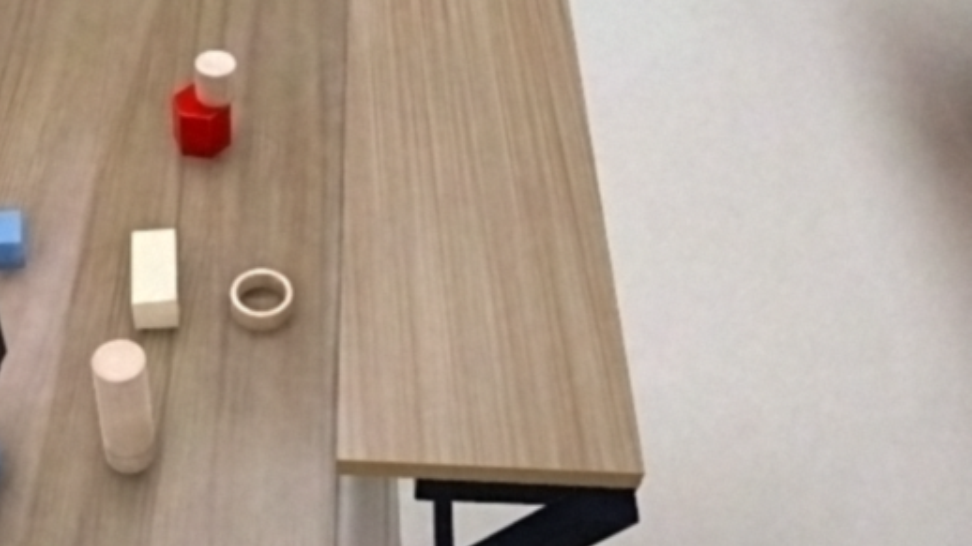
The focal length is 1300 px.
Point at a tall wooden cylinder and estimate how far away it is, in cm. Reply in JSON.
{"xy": [117, 363], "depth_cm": 70.8}
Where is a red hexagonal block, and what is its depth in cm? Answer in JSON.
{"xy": [190, 132], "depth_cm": 93.1}
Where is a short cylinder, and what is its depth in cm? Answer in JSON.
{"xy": [211, 66], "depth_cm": 91.2}
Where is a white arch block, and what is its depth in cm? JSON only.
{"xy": [156, 271], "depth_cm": 83.6}
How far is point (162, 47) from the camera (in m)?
1.031
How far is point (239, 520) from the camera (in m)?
0.747
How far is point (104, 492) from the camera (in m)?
0.754
